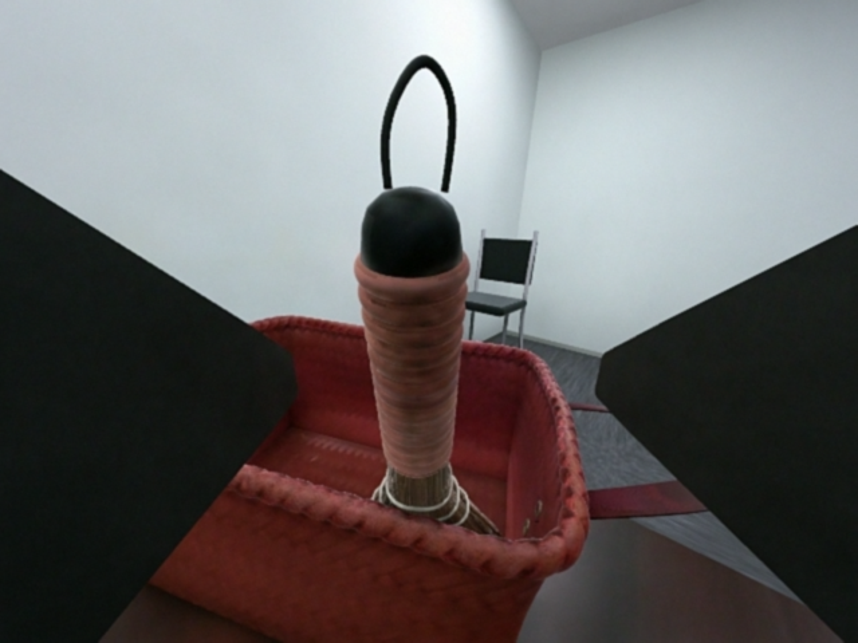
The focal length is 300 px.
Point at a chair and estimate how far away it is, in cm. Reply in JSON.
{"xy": [500, 307], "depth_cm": 185.1}
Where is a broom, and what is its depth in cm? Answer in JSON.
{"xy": [401, 224], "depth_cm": 5.5}
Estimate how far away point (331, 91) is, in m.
1.270
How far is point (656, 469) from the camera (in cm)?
144.4
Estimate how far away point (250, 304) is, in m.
1.189
